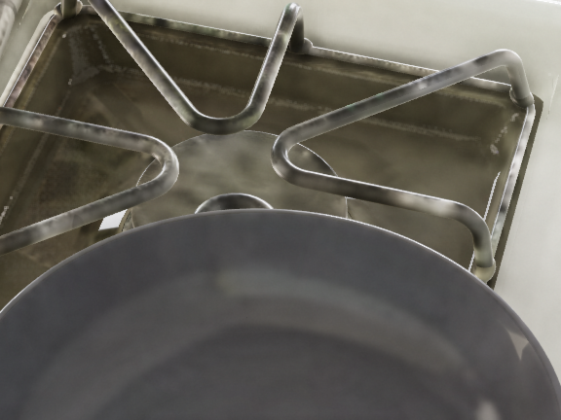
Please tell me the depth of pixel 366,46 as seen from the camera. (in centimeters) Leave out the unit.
100
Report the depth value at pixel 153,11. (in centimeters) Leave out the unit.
102
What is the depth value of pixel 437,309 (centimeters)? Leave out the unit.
81
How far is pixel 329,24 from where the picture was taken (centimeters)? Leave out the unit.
101
